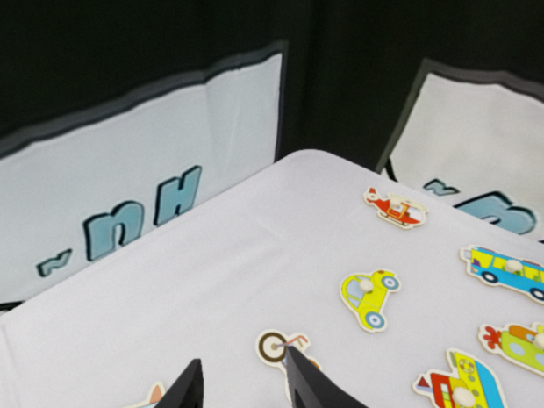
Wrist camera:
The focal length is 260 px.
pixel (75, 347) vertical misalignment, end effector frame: 8.7 cm down.
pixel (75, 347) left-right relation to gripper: Left.
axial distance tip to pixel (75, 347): 11.4 cm.
